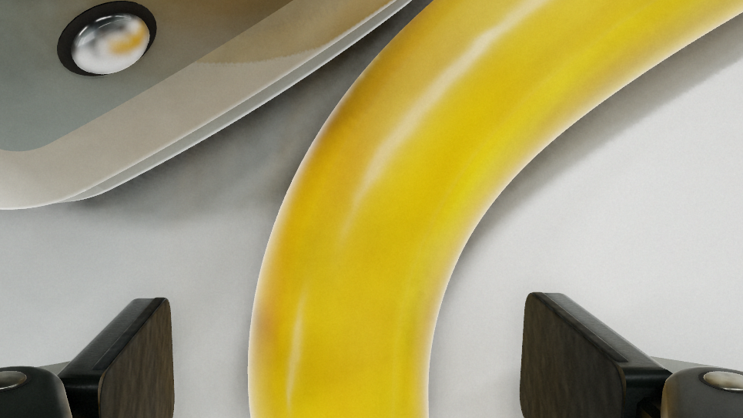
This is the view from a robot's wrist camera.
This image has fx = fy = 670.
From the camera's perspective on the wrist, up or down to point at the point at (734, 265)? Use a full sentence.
To aim directly at the point at (734, 265), the end effector must shift, in its own camera frame, up.
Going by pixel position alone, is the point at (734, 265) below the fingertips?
No.
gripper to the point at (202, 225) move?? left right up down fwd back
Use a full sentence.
From the current fingertip position, the point at (202, 225) is reached by moving 1.2in left, 0.6in up and 1.5in forward.
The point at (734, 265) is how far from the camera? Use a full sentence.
The distance between the lens and the point at (734, 265) is 5.4in.
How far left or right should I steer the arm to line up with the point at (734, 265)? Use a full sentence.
With respect to the gripper tips, the lateral displacement of the point at (734, 265) is 3.1in right.
